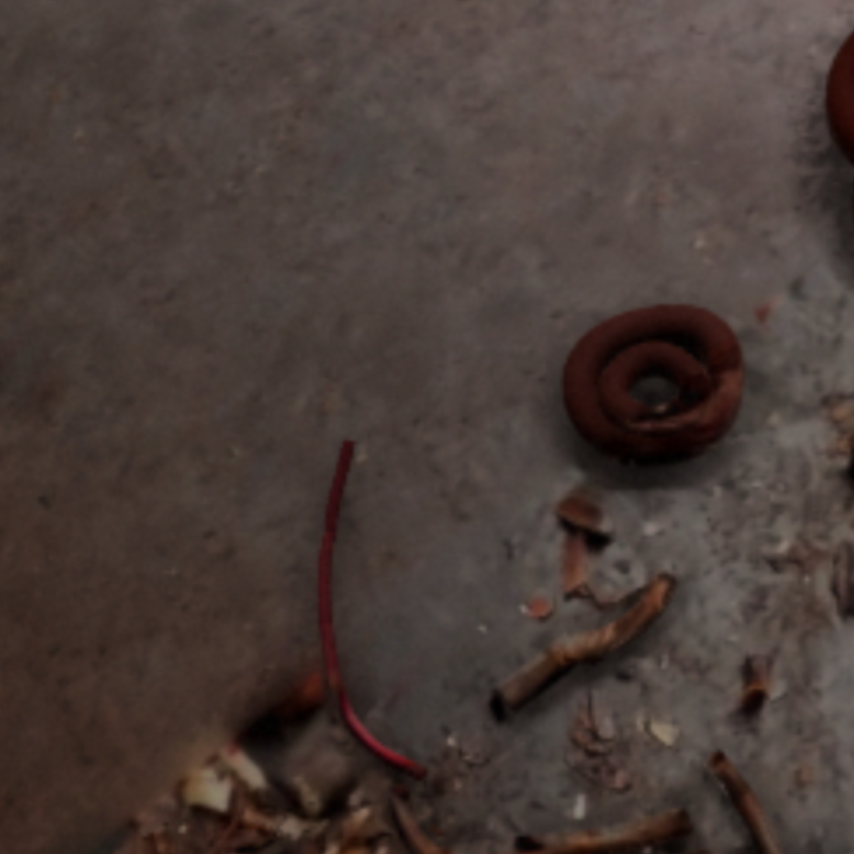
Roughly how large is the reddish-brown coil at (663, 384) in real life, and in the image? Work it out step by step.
True size: about 4.6 cm
Endpoints: (564, 401), (744, 371)
Size in the image = sqrt((744 - 564)^2 + (401 - 371)^2) = 182 px
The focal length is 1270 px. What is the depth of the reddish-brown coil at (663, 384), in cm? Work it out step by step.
Distance from the camera = focal length * true size / size in the image = 1270 * 4.6 / 182 = 32.1 cm
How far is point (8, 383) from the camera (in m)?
0.358
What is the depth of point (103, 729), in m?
0.313
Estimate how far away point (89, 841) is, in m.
0.302
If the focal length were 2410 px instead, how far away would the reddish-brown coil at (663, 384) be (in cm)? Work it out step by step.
Distance from the camera = focal length * true size / size in the image = 2410 * 4.6 / 182 = 60.9 cm
